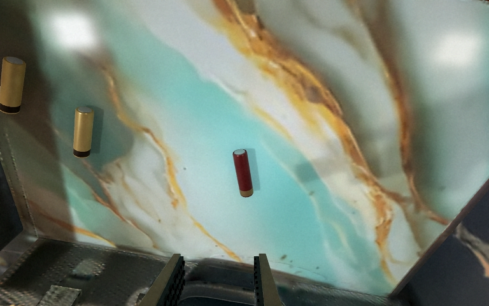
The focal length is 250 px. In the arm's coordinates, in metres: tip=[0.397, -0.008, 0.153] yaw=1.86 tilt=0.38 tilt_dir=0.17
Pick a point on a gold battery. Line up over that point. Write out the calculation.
Gold battery: at (15, 76)
Going straight down, the gripper lands at: (234, 170)
Offset right in the image ≈ -0.176 m
Offset up in the image ≈ 0.093 m
Image right, in the arm's axes = (cos(yaw), sin(yaw)) = (cos(1.86), sin(1.86)) = (-0.285, 0.958)
Image up, in the arm's axes = (-sin(yaw), cos(yaw)) = (-0.958, -0.285)
Move = offset right × image right + offset up × image up = -0.176 × (-0.285, 0.958) + 0.093 × (-0.958, -0.285) = (-0.039, -0.195) m
Target = tip + move = (0.397, -0.008) + (-0.039, -0.195) = (0.358, -0.203) m
Length of the move = √((-0.039)² + (-0.195)²) = 0.199 m
Already lined up (within 0.02 m)? 0.199 ≥ 0.02, so no
